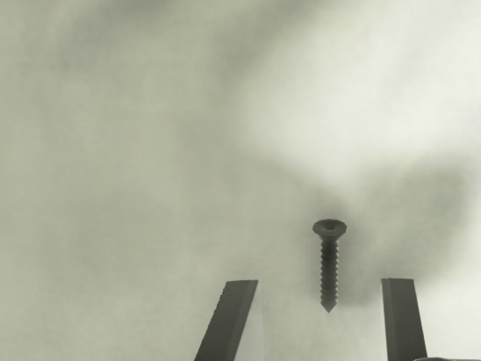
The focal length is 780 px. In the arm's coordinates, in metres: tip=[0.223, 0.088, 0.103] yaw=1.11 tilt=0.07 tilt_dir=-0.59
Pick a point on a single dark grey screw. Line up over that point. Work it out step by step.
Single dark grey screw: at (327, 300)
Spot straight below the gripper: (326, 276)
Gap right in the picture ≈ 0.000 m
Gap up in the picture ≈ -0.007 m
Picture right, in the arm's axes = (cos(yaw), sin(yaw)) = (cos(1.11), sin(1.11)) = (0.445, 0.896)
Picture up, in the arm's axes = (-sin(yaw), cos(yaw)) = (-0.896, 0.445)
Move = gap right × picture right + gap up × picture up = 0.000 × (0.445, 0.896) + (-0.007) × (-0.896, 0.445) = (0.006, -0.003) m
Goal = tip + move = (0.223, 0.088) + (0.006, -0.003) = (0.229, 0.085) m
Length of the move = √(0.006² + (-0.003)²) = 0.007 m
Lined up already (within 0.02 m)? 0.007 < 0.02, so yes
